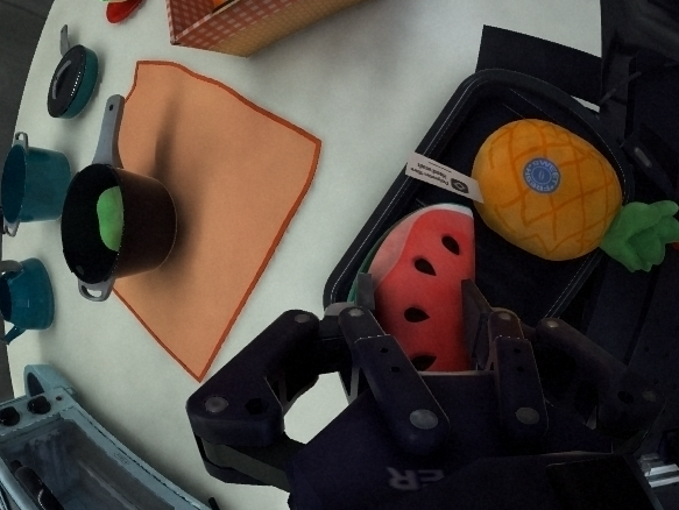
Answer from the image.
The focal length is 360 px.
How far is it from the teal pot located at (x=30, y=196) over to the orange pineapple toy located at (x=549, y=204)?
55 cm

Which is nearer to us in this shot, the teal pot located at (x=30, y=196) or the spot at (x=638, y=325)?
The spot at (x=638, y=325)

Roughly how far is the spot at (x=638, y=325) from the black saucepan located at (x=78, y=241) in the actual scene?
55 cm

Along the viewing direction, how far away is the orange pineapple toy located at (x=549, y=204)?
18 cm

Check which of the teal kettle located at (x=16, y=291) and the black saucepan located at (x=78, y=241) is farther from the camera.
The teal kettle

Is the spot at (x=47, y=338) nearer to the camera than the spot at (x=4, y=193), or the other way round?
The spot at (x=4, y=193)

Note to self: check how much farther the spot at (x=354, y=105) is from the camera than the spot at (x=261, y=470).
21 cm

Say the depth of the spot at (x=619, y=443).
7 cm

